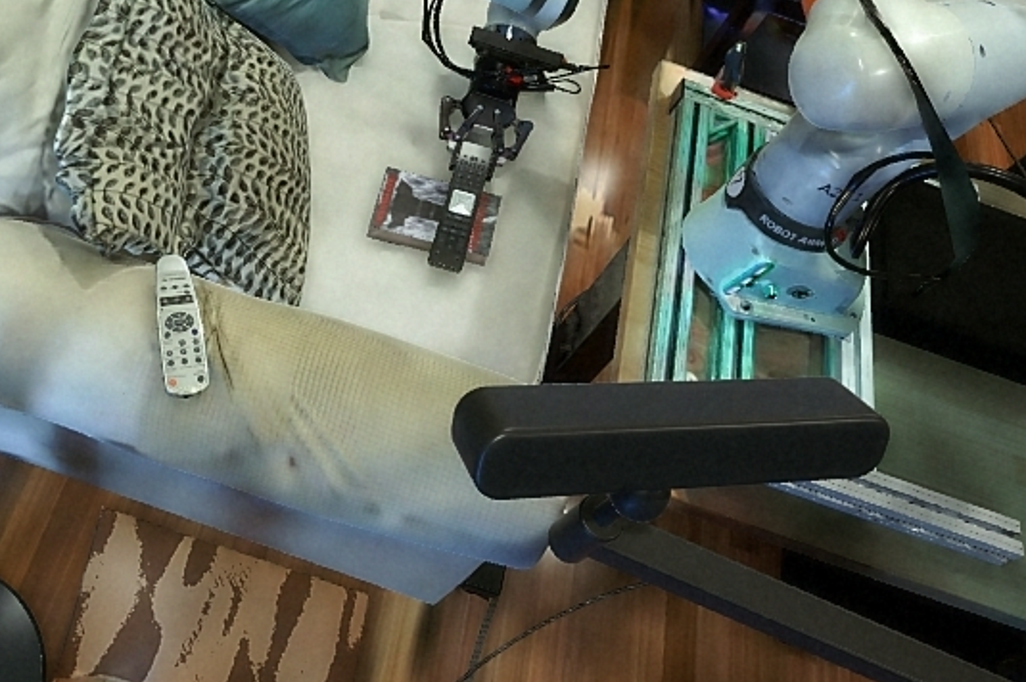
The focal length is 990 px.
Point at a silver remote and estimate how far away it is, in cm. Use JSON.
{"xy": [190, 355], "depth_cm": 102.6}
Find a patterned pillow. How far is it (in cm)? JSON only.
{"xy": [233, 129], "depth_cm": 127.6}
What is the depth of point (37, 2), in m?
1.099
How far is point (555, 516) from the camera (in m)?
1.073
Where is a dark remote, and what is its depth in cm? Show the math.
Pixel: (463, 204)
Endpoints: (443, 269), (477, 144)
Size in the image = √((477 - 443)² + (269 - 144)²) = 130 px
True size ≈ 19.1 cm
Depth = focal length · true size / size in the image = 990 · 19.1 / 130 = 145.5 cm
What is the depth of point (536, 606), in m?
1.657
